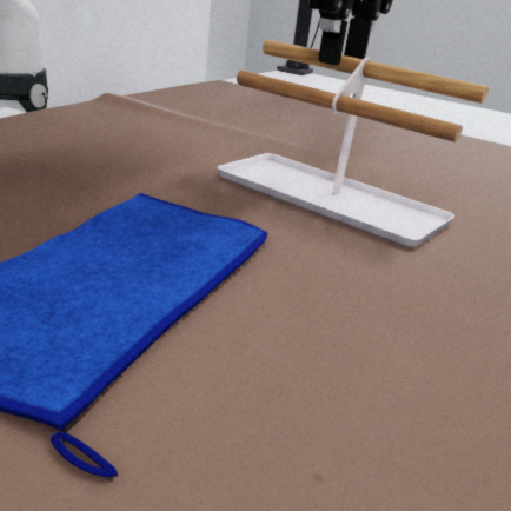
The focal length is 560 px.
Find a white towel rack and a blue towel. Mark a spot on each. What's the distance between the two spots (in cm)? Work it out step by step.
White towel rack: pixel (307, 187), depth ≈ 62.6 cm
Blue towel: pixel (28, 345), depth ≈ 32.7 cm
Gap in the image plane ≈ 25.9 cm
Depth gap = 62.6 - 32.7 = 29.9 cm
Total distance = √(gap in the image plane² + depth gap²) = √(25.9² + 29.9²) = 39.6 cm
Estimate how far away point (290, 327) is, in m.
0.386
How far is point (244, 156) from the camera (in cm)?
71.1
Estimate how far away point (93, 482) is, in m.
0.258
